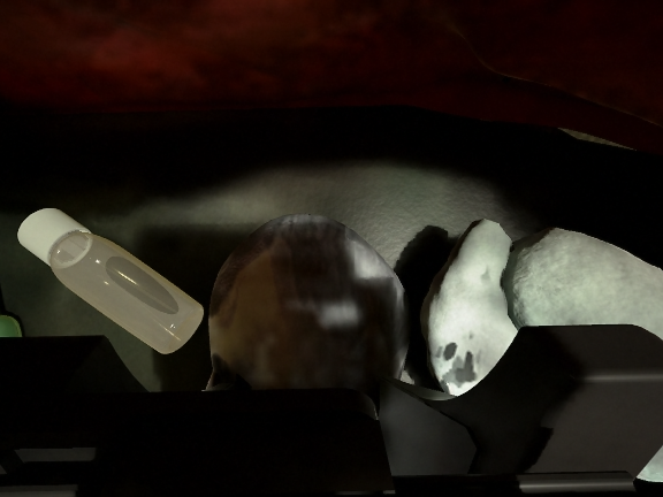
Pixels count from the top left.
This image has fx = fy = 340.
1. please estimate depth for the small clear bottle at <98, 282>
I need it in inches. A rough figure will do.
6 in
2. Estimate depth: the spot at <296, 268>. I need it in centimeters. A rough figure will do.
14 cm
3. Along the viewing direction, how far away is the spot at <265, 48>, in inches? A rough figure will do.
6 in
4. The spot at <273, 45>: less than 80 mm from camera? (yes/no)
no
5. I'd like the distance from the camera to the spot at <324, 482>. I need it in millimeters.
34 mm
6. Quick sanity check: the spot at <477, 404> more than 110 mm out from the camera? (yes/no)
no
